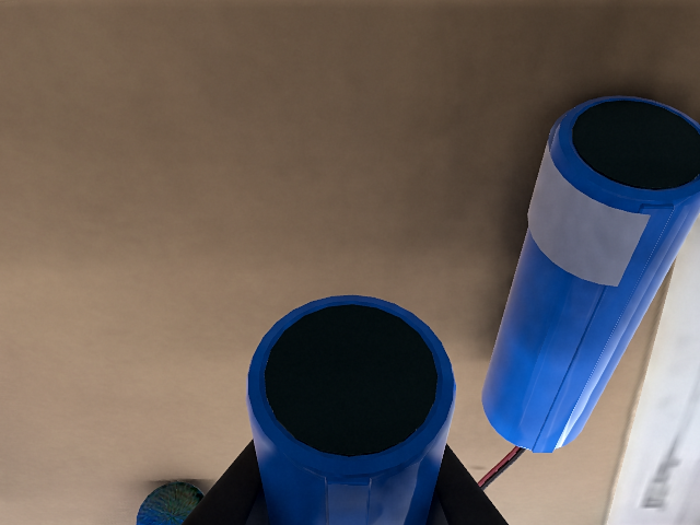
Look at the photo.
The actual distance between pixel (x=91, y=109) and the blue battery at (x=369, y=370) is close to 65 mm.
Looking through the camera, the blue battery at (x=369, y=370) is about 76 mm away.
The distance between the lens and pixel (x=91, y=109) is 113 mm.
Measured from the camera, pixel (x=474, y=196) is 125 mm away.
